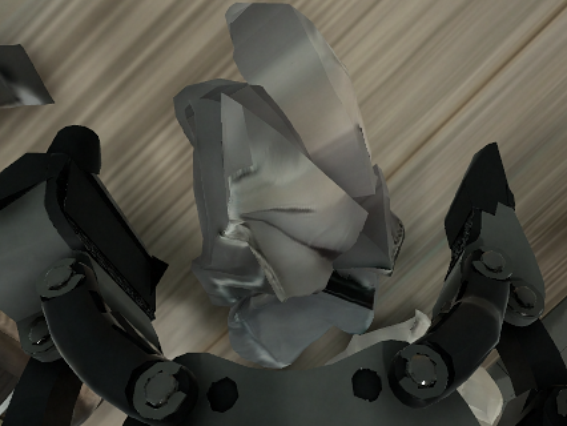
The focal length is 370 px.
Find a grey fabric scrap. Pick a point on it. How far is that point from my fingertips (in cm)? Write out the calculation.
Where the fingertips would meet: pixel (294, 148), depth ≈ 13.1 cm
Grey fabric scrap: pixel (265, 252), depth ≈ 10.7 cm
Ahead = object depth − fingertip depth = 10.7 − 13.1 = -2.4 cm
Right of the fingertips ≈ -0.7 cm
Down from the fingertips ≈ 3.4 cm
Distance = √(ahead² + right² + down²) = √((-2.4)² + (-0.7)² + 3.4²) = 4.2 cm
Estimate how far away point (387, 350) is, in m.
0.07
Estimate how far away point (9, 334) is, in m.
0.14
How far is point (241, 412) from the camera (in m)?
0.06
